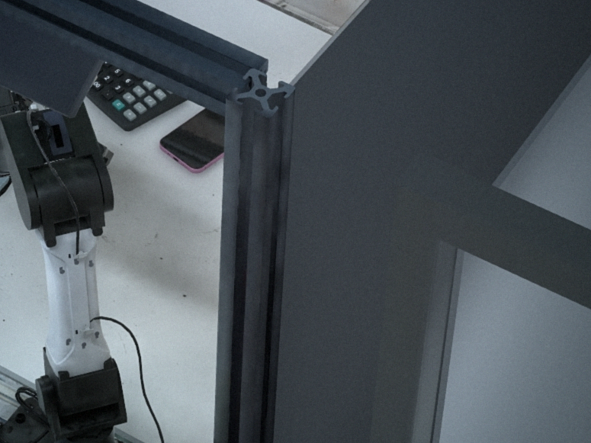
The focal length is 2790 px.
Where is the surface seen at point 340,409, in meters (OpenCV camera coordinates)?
(0.044, 0.183, 2.716)

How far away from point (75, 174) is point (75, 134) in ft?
0.155

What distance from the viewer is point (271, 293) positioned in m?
2.302

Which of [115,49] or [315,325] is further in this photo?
[315,325]

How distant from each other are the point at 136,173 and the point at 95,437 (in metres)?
0.477

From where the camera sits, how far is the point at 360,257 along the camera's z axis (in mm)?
2557

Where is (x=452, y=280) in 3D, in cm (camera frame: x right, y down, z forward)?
(16.2, 6.1, 287.9)

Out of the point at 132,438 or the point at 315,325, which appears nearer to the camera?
the point at 315,325

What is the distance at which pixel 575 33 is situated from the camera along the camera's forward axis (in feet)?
9.529

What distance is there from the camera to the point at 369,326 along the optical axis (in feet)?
8.797

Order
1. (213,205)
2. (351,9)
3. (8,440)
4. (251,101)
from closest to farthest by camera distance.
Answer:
(251,101) < (8,440) < (213,205) < (351,9)

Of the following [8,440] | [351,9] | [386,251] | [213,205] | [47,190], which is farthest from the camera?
[351,9]

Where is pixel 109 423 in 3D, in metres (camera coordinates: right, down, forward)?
(-0.204, 0.222, 3.059)

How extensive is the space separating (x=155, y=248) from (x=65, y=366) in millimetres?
383

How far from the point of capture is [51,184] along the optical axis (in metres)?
2.857

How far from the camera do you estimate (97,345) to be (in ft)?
9.827

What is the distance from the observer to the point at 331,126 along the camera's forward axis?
91.52 inches

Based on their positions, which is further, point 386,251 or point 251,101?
point 386,251

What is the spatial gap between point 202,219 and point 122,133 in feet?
0.577

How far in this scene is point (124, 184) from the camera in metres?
3.418

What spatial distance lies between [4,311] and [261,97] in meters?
1.207

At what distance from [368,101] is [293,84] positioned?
0.184m

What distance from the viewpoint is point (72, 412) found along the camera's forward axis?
3.036 metres
